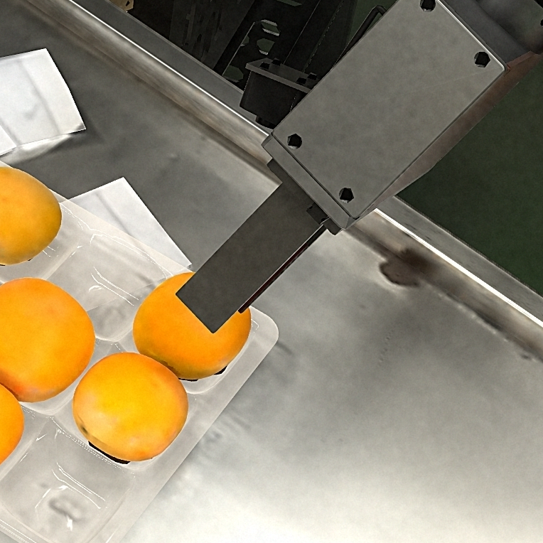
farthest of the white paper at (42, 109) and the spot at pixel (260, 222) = white paper at (42, 109)
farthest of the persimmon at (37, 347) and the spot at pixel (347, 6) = spot at pixel (347, 6)
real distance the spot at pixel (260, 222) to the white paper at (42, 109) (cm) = 25.1
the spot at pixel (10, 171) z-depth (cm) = 80.4
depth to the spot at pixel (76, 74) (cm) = 90.9
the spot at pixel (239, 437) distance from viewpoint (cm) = 78.0
